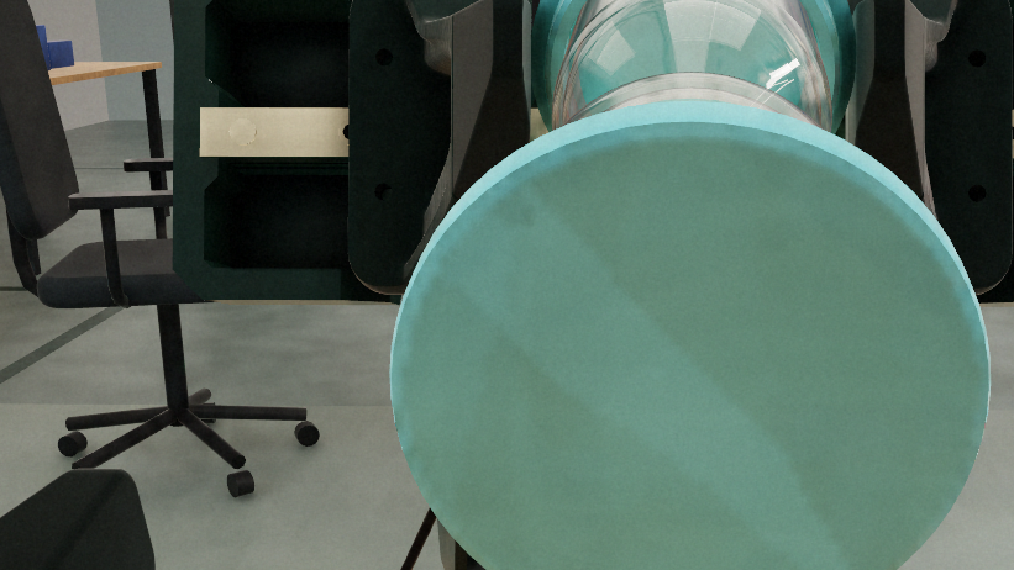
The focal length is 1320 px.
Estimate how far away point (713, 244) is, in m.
0.094
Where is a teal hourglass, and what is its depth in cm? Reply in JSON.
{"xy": [677, 289], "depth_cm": 9.6}
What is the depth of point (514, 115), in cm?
18.0
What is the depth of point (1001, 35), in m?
0.235
